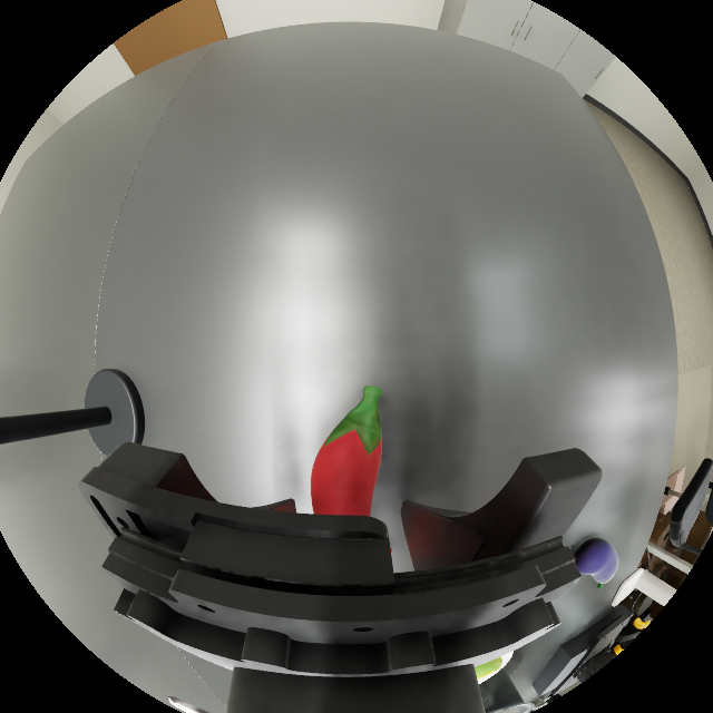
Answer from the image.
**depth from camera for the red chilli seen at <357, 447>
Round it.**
I'd say 5 in.

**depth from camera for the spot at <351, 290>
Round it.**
I'd say 6 in.

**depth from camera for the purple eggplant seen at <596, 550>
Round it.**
I'd say 5 in.

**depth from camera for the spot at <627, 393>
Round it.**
I'd say 6 in.

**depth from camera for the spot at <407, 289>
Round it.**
I'd say 6 in.

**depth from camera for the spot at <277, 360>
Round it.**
I'd say 6 in.

